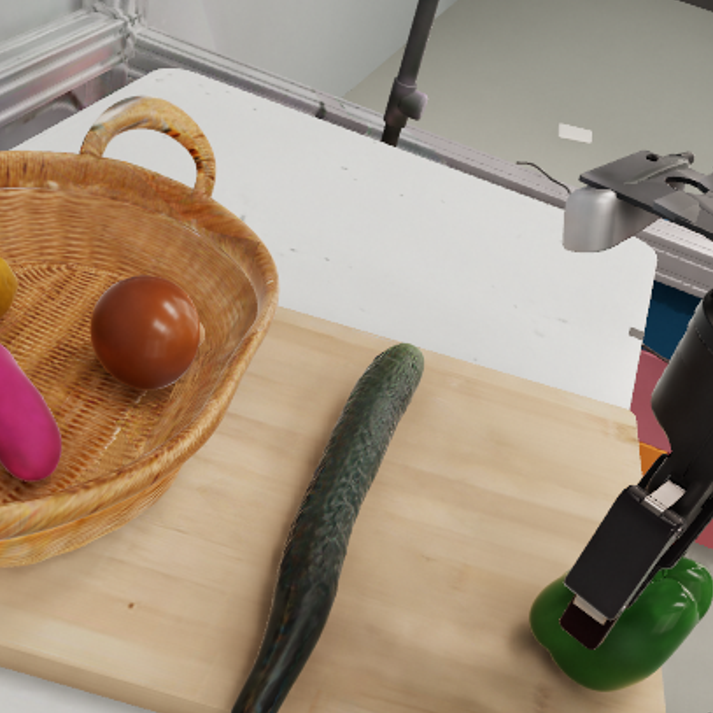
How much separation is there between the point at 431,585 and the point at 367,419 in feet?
0.372

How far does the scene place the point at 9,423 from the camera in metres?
0.517

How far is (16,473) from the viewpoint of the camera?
0.511m

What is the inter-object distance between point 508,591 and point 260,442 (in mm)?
183

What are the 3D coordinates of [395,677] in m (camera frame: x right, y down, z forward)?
(0.020, 0.168, 0.489)

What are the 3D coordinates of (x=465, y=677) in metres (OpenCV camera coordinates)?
(0.058, 0.172, 0.499)

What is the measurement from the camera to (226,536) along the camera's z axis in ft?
1.771

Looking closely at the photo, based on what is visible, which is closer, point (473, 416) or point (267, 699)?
point (267, 699)

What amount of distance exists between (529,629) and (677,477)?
0.539ft

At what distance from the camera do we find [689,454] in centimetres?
40.8

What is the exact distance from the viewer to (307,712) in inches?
18.10

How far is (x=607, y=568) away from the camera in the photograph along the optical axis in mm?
409

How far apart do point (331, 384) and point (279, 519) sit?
0.143 m

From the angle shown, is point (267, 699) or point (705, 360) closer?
point (705, 360)

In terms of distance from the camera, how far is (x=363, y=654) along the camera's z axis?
1.627 ft

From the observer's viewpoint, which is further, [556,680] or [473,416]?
[473,416]

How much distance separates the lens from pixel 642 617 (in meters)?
0.467
